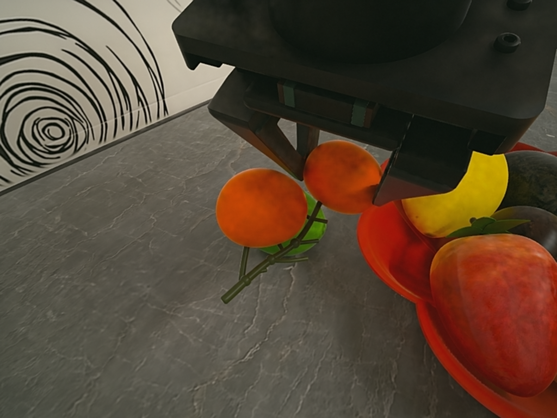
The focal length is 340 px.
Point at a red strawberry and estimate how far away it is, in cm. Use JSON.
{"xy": [493, 334], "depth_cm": 15.1}
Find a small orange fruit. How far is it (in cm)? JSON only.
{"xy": [249, 219], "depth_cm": 14.3}
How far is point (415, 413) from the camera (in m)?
0.183
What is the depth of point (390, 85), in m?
0.082
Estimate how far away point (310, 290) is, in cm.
24.2
